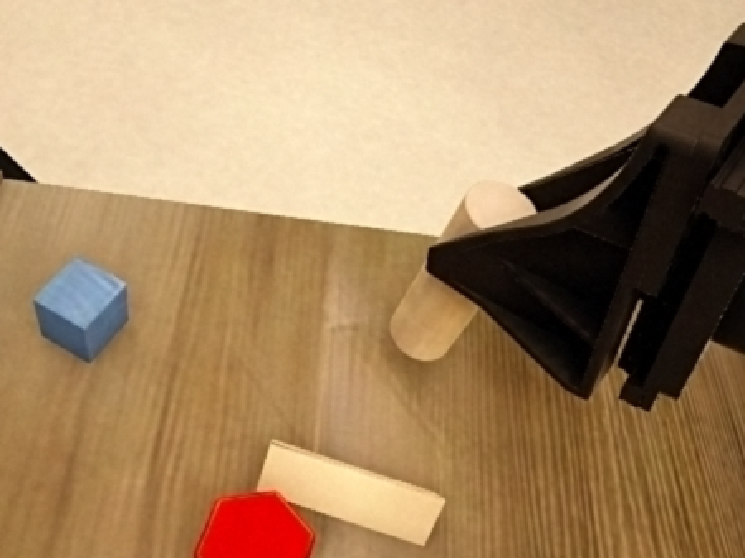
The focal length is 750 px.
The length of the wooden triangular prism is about 7cm.
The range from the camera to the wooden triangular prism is 31cm.
